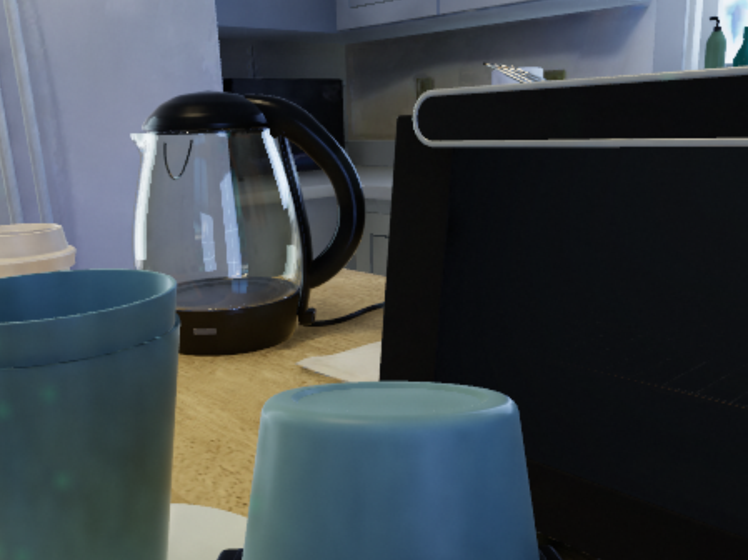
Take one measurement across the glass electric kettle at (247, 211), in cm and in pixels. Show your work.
Physical size ~ 22.6 cm
Endpoints: (246, 95), (250, 353)
Size in pixels = sqrt((250 - 246)**2 + (353 - 95)**2) = 258 px
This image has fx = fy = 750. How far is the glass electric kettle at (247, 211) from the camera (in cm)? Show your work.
Depth = focal length * physical size / size in pixels = 750 * 22.6 / 258 = 65.7 cm
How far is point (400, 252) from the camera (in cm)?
39.6
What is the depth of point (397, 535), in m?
0.130
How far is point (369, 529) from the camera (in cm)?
13.0
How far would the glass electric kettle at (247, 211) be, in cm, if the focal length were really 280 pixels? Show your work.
Depth = focal length * physical size / size in pixels = 280 * 22.6 / 258 = 24.5 cm
